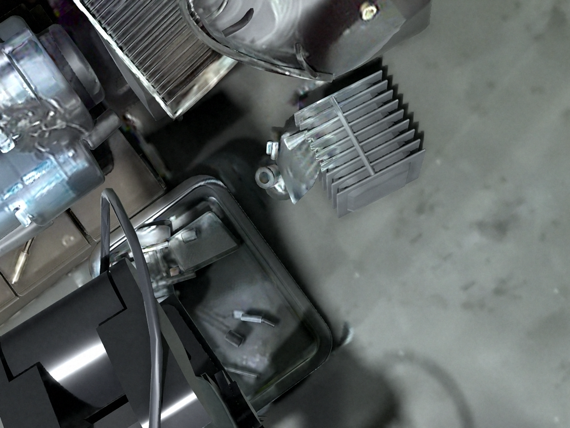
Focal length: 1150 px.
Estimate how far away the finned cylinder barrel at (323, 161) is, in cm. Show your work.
Real size ~ 18.5 cm
Edges: (266, 191), (409, 119)
Size in pixels = sqrt((409 - 266)**2 + (191 - 119)**2) = 160 px
Depth = focal length * real size / size in pixels = 1150 * 18.5 / 160 = 133.0 cm
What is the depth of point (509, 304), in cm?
132.3
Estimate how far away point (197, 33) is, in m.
1.193
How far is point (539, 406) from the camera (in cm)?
129.8
